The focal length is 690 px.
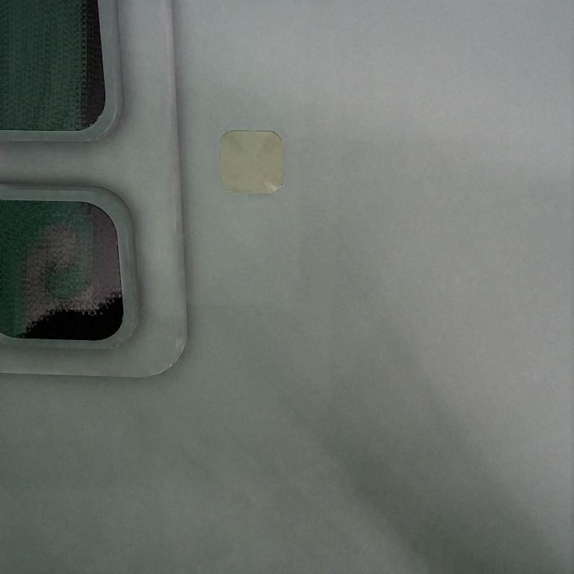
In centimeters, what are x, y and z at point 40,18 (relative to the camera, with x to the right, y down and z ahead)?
(-1.8, -2.0, 5.0)

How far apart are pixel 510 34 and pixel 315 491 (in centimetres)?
4.4

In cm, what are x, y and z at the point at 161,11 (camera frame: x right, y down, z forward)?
(-0.9, -2.1, 5.2)

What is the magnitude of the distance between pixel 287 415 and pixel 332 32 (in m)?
0.03

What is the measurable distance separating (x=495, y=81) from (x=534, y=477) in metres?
0.04

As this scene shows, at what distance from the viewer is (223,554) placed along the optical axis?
0.07 m

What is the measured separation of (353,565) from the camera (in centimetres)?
7.1

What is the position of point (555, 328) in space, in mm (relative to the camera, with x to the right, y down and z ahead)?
(23, 4, 60)

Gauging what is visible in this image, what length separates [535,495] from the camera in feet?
0.22

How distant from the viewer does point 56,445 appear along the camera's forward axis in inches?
2.66

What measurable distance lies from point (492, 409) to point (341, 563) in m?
0.02

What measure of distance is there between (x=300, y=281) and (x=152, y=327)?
0.045 ft

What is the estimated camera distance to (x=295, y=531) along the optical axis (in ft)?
0.23

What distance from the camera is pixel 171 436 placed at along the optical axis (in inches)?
2.61

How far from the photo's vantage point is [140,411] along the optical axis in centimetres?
6.6

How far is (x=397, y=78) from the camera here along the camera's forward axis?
0.176 ft

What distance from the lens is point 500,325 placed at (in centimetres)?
6.0
